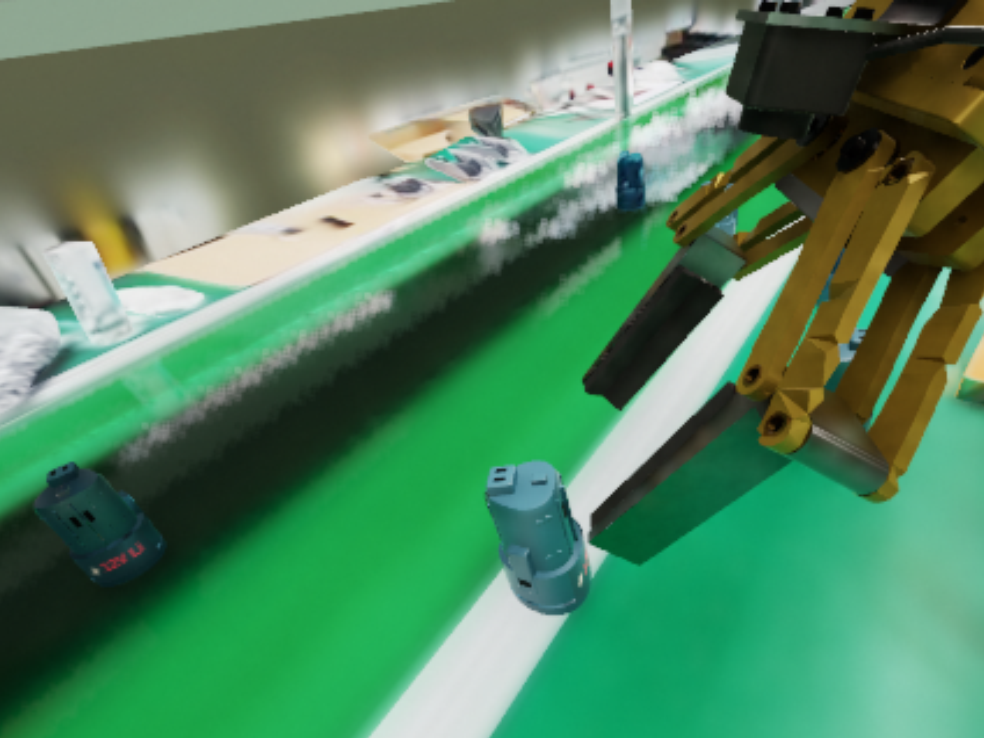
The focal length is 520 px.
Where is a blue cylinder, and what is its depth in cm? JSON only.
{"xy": [527, 518], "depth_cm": 23.2}
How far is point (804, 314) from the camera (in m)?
0.121
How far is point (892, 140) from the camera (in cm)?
12.0
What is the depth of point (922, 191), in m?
0.107
